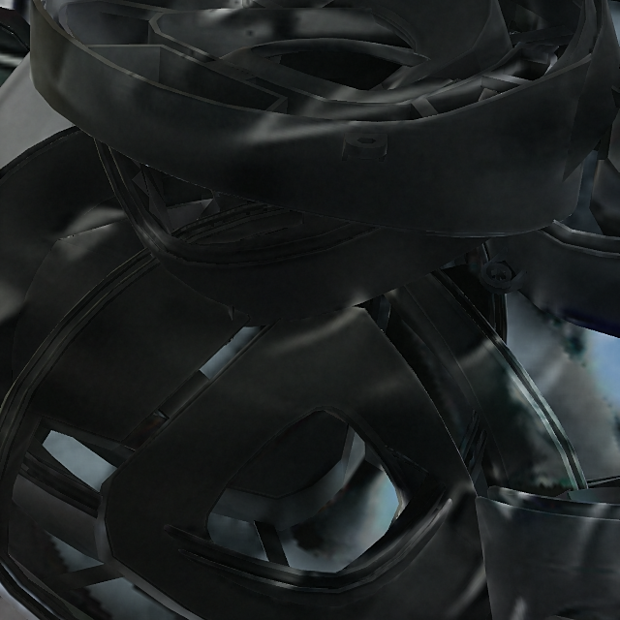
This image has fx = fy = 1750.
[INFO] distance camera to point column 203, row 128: 37.5 cm
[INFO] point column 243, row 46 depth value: 44.3 cm
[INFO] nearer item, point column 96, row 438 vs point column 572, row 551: point column 572, row 551
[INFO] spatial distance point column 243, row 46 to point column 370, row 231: 6.8 cm
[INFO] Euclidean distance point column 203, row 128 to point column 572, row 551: 11.9 cm
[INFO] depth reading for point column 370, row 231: 40.6 cm
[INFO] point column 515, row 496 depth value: 36.3 cm
